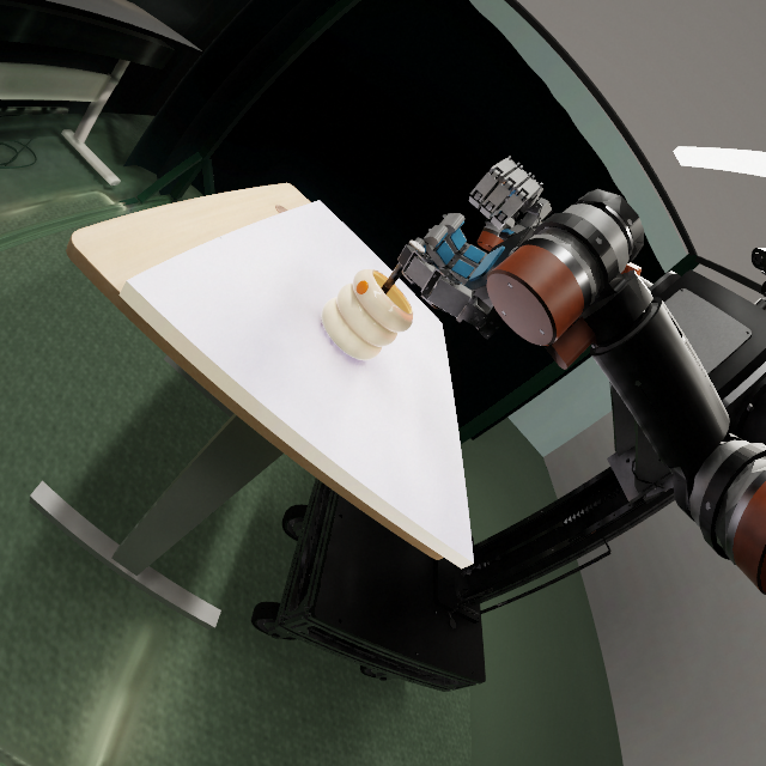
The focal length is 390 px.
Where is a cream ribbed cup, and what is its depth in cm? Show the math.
Location: (353, 311)
Endpoints: (341, 288), (391, 342)
Span in the image = sqrt((391 - 341)**2 + (342 - 288)**2) = 74 px
Real span ~ 10.1 cm
Distance = focal length * real span / span in the image = 390 * 10.1 / 74 = 53.2 cm
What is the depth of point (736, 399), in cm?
40.3
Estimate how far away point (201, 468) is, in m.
0.466
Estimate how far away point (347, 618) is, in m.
0.658
